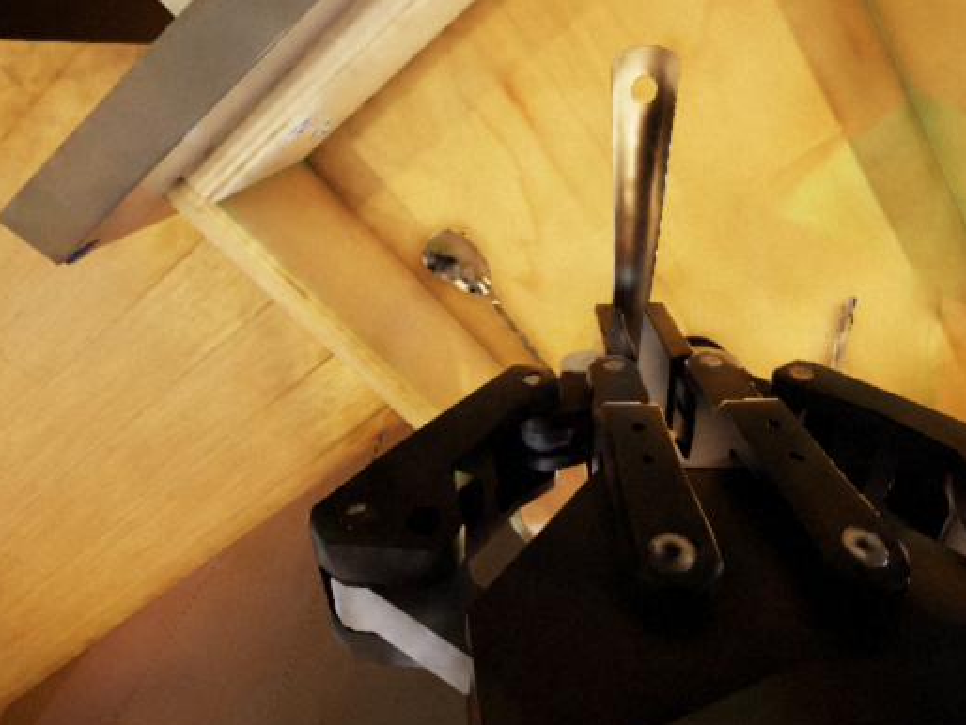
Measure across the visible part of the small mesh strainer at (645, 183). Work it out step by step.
True size ≈ 6.8 cm
Edges: (645, 45), (645, 308)
Size in pixels = 308 - 45 = 263 px
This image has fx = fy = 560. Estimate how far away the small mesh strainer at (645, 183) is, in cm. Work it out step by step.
Distance = focal length * true size / size in pixels = 560 * 6.8 / 263 = 14.5 cm
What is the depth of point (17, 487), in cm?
109.2
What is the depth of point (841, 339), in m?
0.30
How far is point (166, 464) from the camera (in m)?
1.08
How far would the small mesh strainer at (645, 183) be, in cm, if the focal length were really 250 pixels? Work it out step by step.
Distance = focal length * true size / size in pixels = 250 * 6.8 / 263 = 6.5 cm
